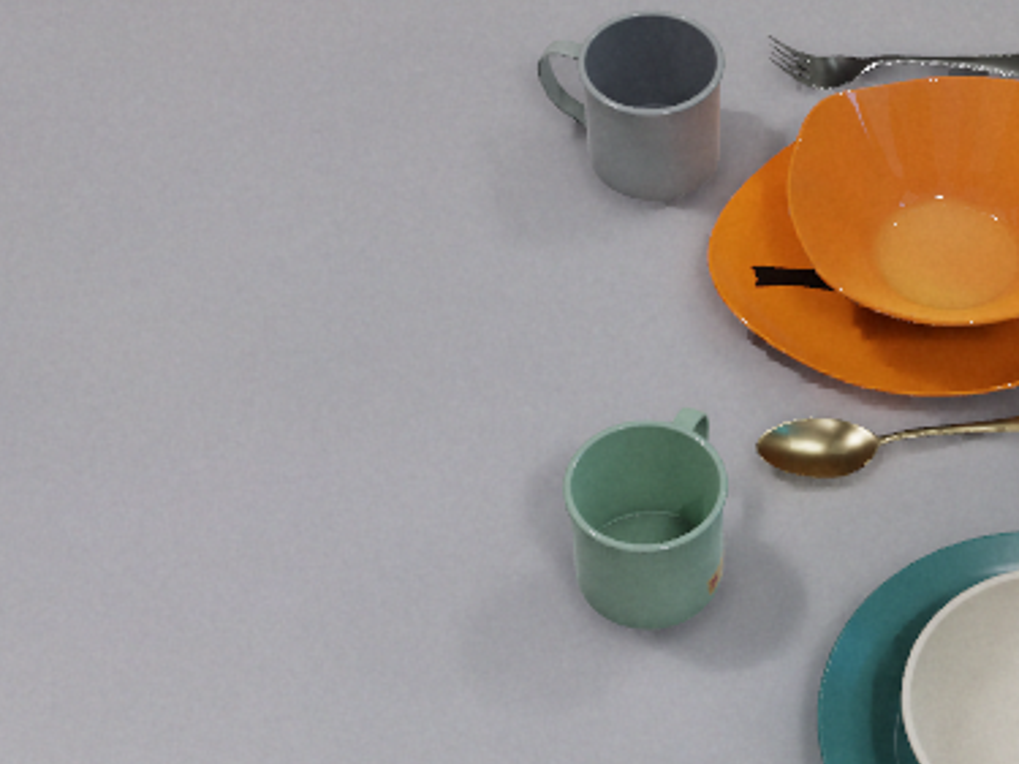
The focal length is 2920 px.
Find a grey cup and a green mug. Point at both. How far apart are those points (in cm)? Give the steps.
Grey cup: pixel (637, 72), depth ≈ 182.0 cm
Green mug: pixel (664, 558), depth ≈ 155.5 cm
Difference across the image ≈ 29.7 cm
Depth difference = 182.0 - 155.5 = 26.5 cm
Distance = √(difference across the image² + depth difference²) = √(29.7² + 26.5²) = 39.8 cm
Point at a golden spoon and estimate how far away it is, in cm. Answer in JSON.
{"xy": [830, 447], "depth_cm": 169.4}
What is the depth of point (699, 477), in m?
1.612
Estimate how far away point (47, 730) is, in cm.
155.4
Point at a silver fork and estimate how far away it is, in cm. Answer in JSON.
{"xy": [851, 69], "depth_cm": 187.3}
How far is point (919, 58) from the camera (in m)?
1.873
